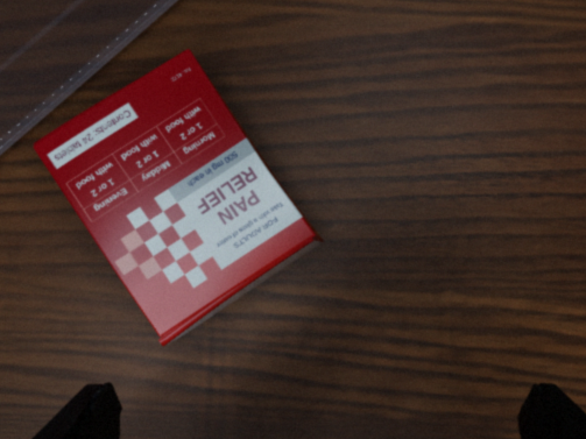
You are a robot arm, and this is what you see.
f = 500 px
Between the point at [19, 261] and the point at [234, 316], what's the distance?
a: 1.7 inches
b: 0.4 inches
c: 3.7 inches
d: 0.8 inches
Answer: c
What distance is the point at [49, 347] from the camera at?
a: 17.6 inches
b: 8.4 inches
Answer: b
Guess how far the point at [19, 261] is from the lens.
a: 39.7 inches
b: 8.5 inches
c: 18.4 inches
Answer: b
